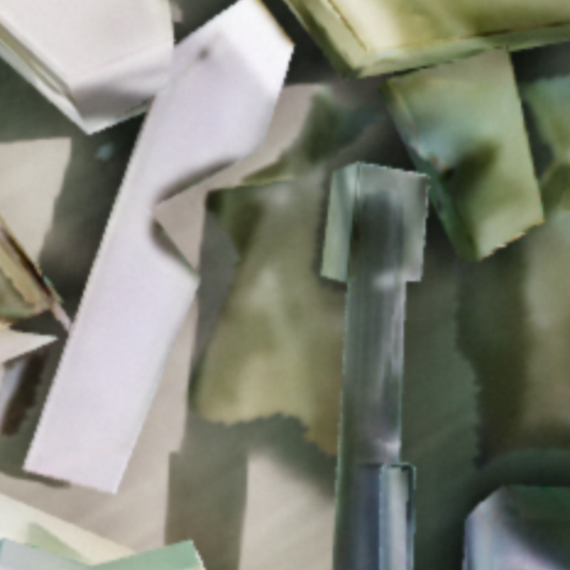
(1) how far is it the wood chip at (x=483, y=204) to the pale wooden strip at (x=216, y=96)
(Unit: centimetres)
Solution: 5.4 centimetres
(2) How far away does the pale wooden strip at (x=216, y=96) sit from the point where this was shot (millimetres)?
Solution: 173 millimetres
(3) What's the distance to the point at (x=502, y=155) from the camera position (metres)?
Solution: 0.185 metres
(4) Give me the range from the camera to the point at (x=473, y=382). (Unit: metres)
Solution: 0.196 metres
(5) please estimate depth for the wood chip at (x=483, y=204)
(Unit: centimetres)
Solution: 18.4 centimetres
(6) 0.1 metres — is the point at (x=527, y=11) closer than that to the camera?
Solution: No
